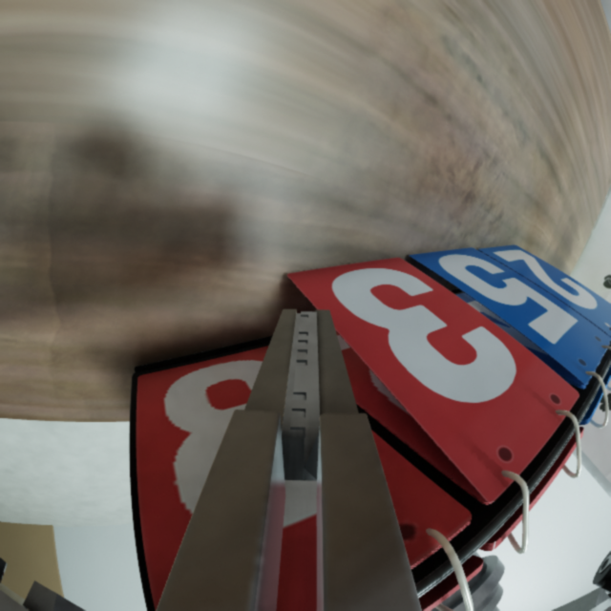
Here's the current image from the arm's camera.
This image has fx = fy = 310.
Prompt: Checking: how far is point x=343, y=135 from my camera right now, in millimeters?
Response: That's 132 mm.

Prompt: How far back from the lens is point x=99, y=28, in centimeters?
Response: Its depth is about 6 cm.

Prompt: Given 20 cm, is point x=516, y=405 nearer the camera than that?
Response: yep

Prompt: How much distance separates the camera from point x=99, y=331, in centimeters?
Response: I'd say 13 cm.

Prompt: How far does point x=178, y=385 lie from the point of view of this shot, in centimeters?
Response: About 14 cm.

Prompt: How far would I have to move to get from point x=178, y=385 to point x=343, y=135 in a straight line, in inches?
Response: I'd say 6 in.

